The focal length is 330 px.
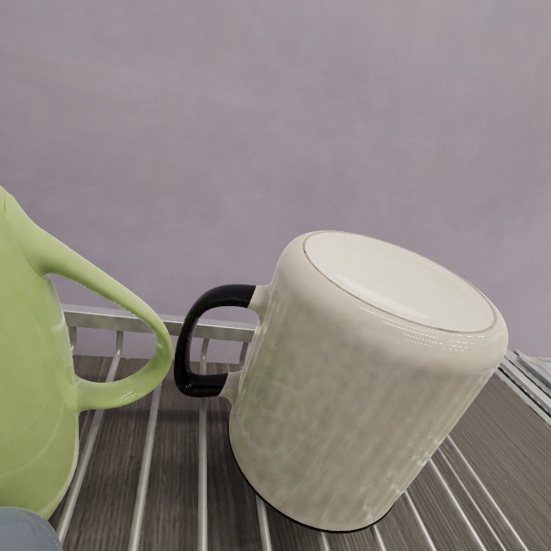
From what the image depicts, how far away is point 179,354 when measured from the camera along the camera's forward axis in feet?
0.476

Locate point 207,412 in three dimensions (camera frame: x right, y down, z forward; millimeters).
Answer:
(-45, 92, 216)

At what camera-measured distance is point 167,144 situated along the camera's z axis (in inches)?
8.99

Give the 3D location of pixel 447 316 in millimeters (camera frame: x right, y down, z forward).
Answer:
(54, 13, 104)

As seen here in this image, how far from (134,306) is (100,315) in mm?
70

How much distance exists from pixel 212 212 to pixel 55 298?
170 mm

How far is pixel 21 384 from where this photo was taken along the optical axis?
79 millimetres

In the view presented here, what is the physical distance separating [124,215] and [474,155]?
0.944 feet

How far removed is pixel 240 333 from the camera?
18.9 centimetres

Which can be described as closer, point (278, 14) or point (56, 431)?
point (56, 431)

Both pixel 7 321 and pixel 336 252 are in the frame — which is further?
pixel 336 252

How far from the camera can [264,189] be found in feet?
0.845

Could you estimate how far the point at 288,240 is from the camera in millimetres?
282

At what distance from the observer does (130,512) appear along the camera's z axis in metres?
0.155

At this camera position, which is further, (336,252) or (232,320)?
(232,320)

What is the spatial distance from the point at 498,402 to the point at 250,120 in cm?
33.2

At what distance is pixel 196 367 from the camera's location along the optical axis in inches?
9.79
